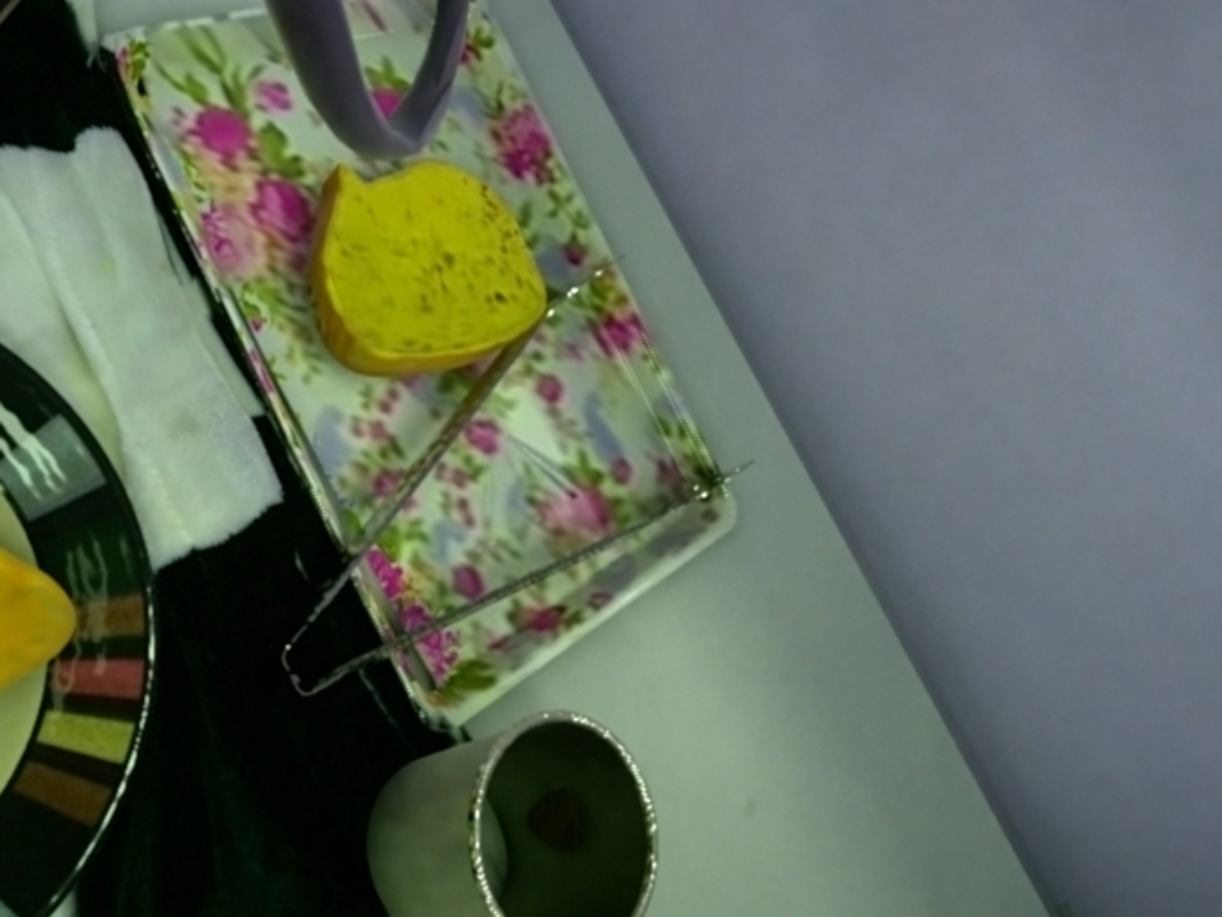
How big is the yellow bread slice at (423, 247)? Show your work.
Real span: about 9.4 cm
Edges: (420, 160), (429, 373)
Apparent span = sqrt((429 - 420)^2 + (373 - 160)^2) = 213 px
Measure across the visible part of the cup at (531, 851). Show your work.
Real span: about 9.9 cm
Edges: (386, 909), (653, 804)
Apparent span = sqrt((653 - 386)^2 + (909 - 804)^2) = 287 px
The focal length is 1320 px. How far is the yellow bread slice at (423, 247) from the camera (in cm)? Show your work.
Depth = focal length * real span / apparent span = 1320 * 9.4 / 213 = 58.3 cm
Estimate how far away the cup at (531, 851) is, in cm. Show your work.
Depth = focal length * real span / apparent span = 1320 * 9.9 / 287 = 45.5 cm
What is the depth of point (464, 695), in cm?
51.6
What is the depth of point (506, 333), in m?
0.570
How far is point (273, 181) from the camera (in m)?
0.557
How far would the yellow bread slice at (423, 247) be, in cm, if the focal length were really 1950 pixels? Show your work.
Depth = focal length * real span / apparent span = 1950 * 9.4 / 213 = 86.1 cm
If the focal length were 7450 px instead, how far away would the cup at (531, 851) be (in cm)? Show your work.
Depth = focal length * real span / apparent span = 7450 * 9.9 / 287 = 257.0 cm
